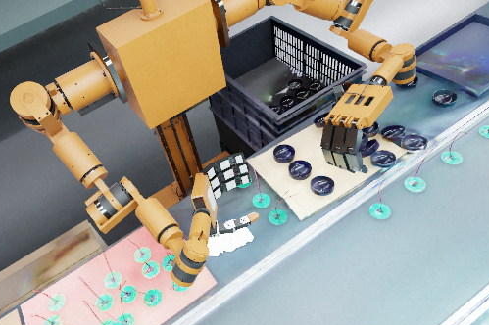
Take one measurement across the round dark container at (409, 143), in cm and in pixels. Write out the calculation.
Actual size: about 8.8 cm
Edge pixels: (400, 143), (427, 143)
Size in the image = 427 - 400 = 27 px
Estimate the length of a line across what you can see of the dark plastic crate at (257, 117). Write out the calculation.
Actual size: about 62.4 cm
Edge pixels: (214, 114), (324, 42)
Size in the image = sqrt((324 - 214)^2 + (114 - 42)^2) = 131 px
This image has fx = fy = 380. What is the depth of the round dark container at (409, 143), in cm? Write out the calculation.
Depth = focal length * actual size / size in the image = 380 * 8.8 / 27 = 123.9 cm
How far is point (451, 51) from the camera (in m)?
1.52
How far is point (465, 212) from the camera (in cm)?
110.1
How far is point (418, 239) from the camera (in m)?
1.08
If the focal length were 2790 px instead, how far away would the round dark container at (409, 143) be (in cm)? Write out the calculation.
Depth = focal length * actual size / size in the image = 2790 * 8.8 / 27 = 909.3 cm
